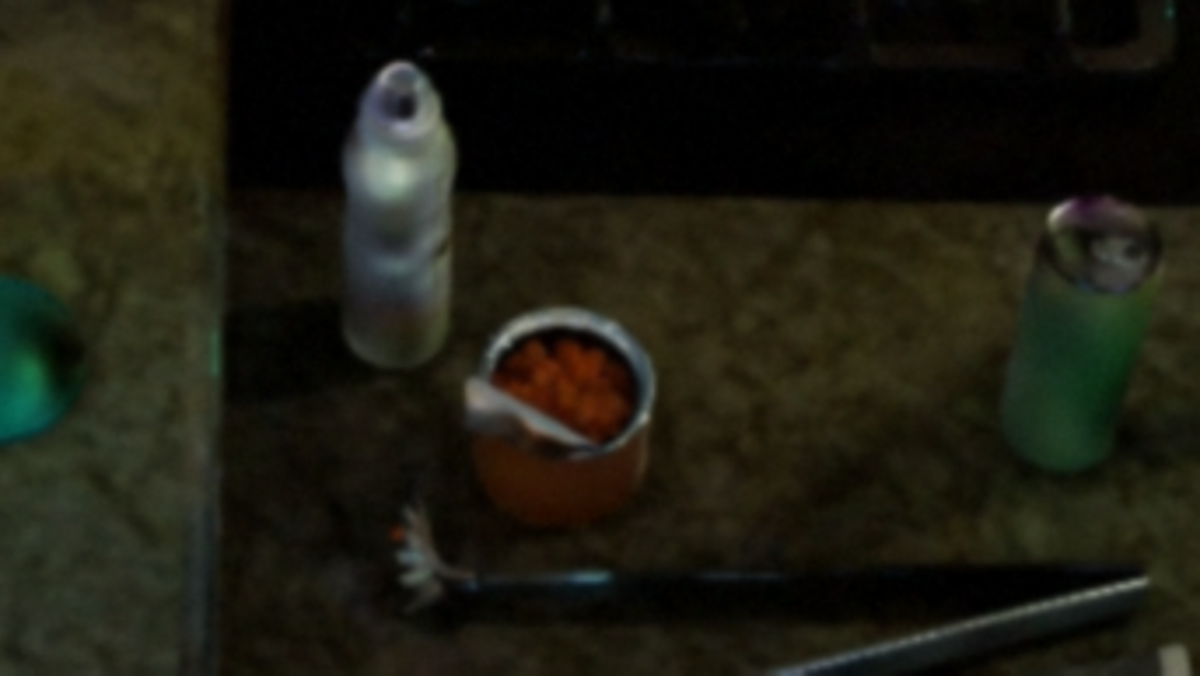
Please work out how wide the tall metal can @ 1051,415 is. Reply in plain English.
Approximately 0.06 m.
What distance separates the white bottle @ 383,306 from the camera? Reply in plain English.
Roughly 2.02 m.
